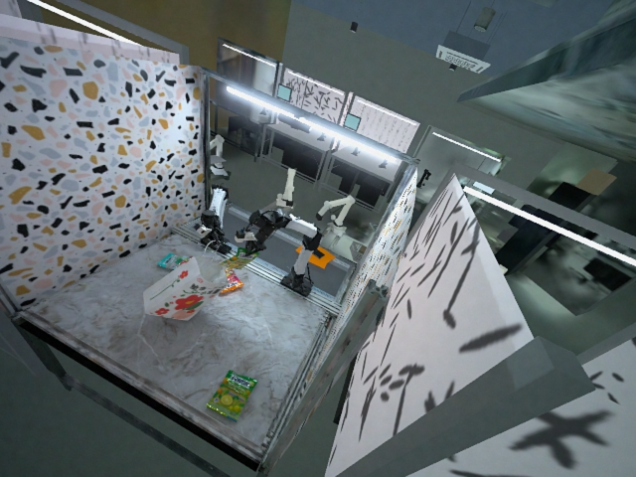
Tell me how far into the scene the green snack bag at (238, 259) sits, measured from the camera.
Approximately 1.138 m.
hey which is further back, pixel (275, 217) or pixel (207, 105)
Pixel (207, 105).
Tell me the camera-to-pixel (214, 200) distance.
Approximately 1.381 m.
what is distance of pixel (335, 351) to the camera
Approximately 0.389 m.
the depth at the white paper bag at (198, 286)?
Approximately 1.031 m.
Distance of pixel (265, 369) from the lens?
Approximately 1.093 m.
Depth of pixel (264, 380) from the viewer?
Approximately 1.057 m.
